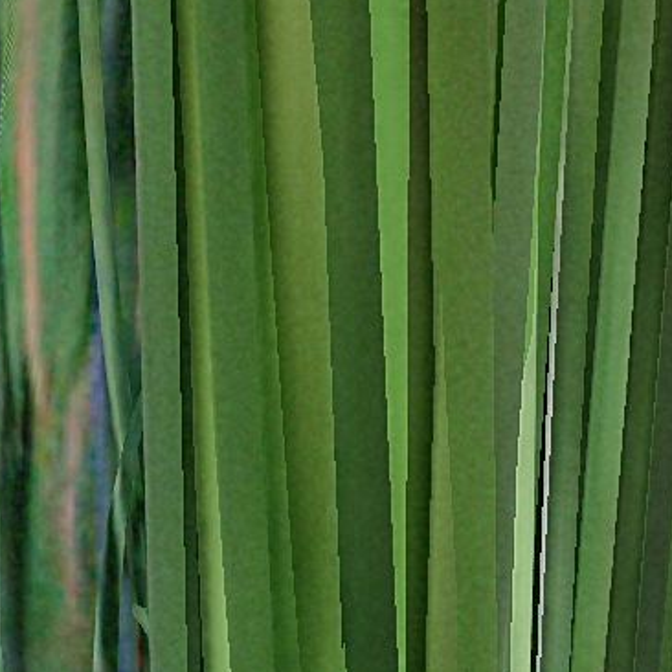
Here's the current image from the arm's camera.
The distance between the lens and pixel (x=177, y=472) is 8.7 cm.
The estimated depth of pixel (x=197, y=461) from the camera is 8.7 cm.
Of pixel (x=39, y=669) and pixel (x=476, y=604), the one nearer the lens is pixel (x=476, y=604).
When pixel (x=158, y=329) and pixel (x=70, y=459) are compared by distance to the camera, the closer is pixel (x=158, y=329).
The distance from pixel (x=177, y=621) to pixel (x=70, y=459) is 12.5 cm.
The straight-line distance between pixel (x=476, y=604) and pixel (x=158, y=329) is 3.7 cm.
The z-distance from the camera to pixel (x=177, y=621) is 8.9 cm.
